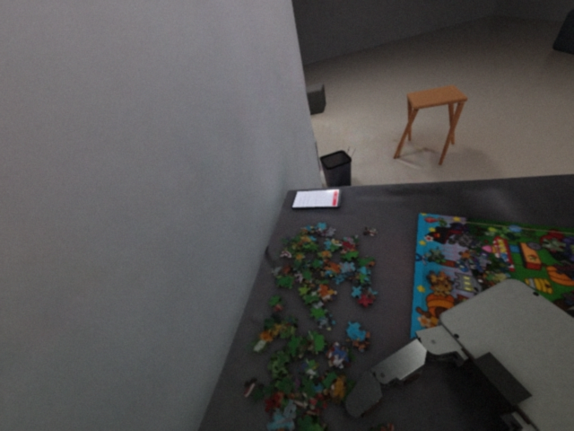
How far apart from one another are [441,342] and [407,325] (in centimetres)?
7.9

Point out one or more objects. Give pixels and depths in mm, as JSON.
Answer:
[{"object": "black wastebasket", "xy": [333, 169], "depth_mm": 1604}, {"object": "wooden stool", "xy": [423, 100], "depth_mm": 1581}, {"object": "cartoon garden puzzle board", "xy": [515, 245], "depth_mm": 396}]

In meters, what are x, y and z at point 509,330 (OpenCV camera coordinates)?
(0.274, 0.142, 0.256)

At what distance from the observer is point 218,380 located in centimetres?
35.8

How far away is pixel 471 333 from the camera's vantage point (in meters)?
0.266

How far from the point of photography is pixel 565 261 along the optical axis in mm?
354

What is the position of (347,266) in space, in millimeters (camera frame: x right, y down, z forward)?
(129, 108, 445)

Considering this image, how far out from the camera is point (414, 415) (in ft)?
0.898

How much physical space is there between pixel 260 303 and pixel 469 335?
1.115 ft

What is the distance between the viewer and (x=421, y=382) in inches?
11.61

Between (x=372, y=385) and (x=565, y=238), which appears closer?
(x=372, y=385)

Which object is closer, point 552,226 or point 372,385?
point 372,385

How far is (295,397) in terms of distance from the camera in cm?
31.5

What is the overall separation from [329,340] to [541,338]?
0.262 meters

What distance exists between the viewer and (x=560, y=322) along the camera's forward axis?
0.809 feet

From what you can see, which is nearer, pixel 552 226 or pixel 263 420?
pixel 263 420

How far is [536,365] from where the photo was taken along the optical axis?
230 mm

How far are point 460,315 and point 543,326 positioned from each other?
0.079 meters
